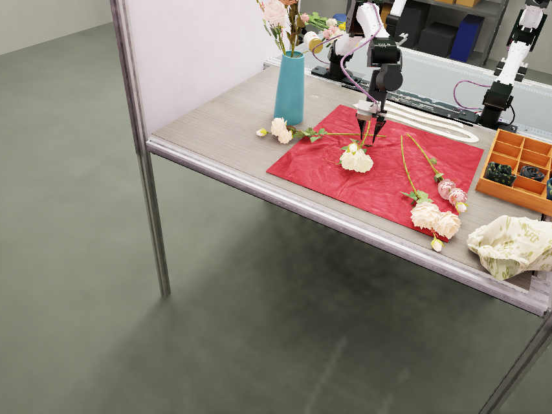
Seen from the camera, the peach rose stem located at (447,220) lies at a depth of 1.05 m.
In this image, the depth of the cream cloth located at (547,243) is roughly 0.91 m.
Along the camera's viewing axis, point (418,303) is 1.87 m out.
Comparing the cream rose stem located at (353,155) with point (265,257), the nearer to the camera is the cream rose stem located at (353,155).
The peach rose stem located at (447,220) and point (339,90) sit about 0.83 m from each other.
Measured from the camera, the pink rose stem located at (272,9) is 1.23 m away.
